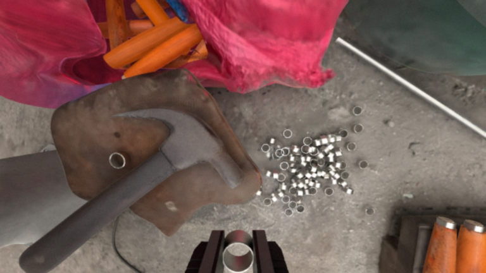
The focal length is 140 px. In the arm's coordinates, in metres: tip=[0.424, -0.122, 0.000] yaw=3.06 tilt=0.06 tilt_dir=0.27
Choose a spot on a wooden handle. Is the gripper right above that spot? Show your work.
Wooden handle: at (443, 235)
Where the gripper would land: (245, 186)
Offset right in the picture ≈ 0.299 m
Offset up in the picture ≈ -0.100 m
Picture right, in the arm's axes = (cos(yaw), sin(yaw)) = (cos(3.06), sin(3.06)) = (-0.997, 0.082)
Picture up, in the arm's axes = (-sin(yaw), cos(yaw)) = (-0.082, -0.997)
Move = offset right × picture right + offset up × picture up = 0.299 × (-0.997, 0.082) + (-0.100) × (-0.082, -0.997) = (-0.290, 0.124) m
Target = tip + move = (0.424, -0.122) + (-0.290, 0.124) = (0.134, 0.002) m
Length of the move = √((-0.290)² + 0.124²) = 0.315 m
Lined up (within 0.02 m)? 0.315 ≥ 0.02, so no
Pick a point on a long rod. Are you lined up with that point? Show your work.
Long rod: at (448, 110)
Where the gripper would land: (245, 186)
Offset right in the picture ≈ 0.376 m
Offset up in the picture ≈ 0.094 m
Picture right, in the arm's axes = (cos(yaw), sin(yaw)) = (cos(3.06), sin(3.06)) = (-0.997, 0.082)
Picture up, in the arm's axes = (-sin(yaw), cos(yaw)) = (-0.082, -0.997)
Move = offset right × picture right + offset up × picture up = 0.376 × (-0.997, 0.082) + 0.094 × (-0.082, -0.997) = (-0.383, -0.063) m
Target = tip + move = (0.424, -0.122) + (-0.383, -0.063) = (0.041, -0.185) m
Length of the move = √((-0.383)² + (-0.063)²) = 0.388 m
Lined up (within 0.02 m)? 0.388 ≥ 0.02, so no
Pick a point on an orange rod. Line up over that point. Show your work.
Orange rod: at (117, 57)
Where the gripper would land: (245, 186)
Offset right in the picture ≈ -0.213 m
Offset up in the picture ≈ 0.181 m
Picture right, in the arm's axes = (cos(yaw), sin(yaw)) = (cos(3.06), sin(3.06)) = (-0.997, 0.082)
Picture up, in the arm's axes = (-sin(yaw), cos(yaw)) = (-0.082, -0.997)
Move = offset right × picture right + offset up × picture up = -0.213 × (-0.997, 0.082) + 0.181 × (-0.082, -0.997) = (0.198, -0.198) m
Target = tip + move = (0.424, -0.122) + (0.198, -0.198) = (0.622, -0.320) m
Length of the move = √(0.198² + (-0.198)²) = 0.280 m
Lined up before moving (within 0.02 m)? 0.280 ≥ 0.02, so no
